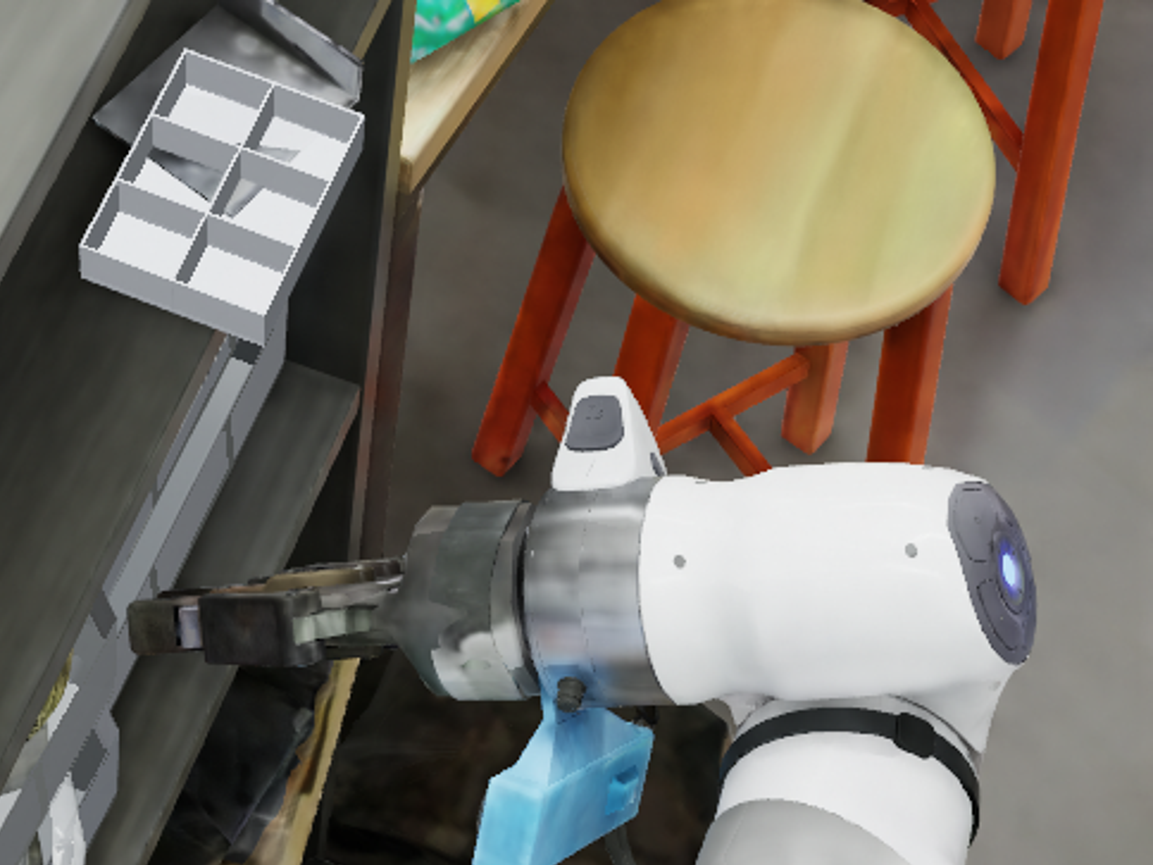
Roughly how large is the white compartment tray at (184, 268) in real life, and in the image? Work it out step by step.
True size ≈ 9.4 cm
Opposite edges: (131, 150), (315, 242)
Size in pixels = √((315 − 131)² + (242 − 150)²) = 206 px
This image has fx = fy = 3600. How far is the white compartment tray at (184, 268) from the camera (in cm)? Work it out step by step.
Distance from the camera = focal length × true size / size in pixels = 3600 × 9.4 / 206 = 164.3 cm
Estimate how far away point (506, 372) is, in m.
3.203
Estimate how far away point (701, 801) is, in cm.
261.7
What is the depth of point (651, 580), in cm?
133.5
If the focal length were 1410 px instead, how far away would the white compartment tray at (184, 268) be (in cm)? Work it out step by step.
Distance from the camera = focal length × true size / size in pixels = 1410 × 9.4 / 206 = 64.3 cm
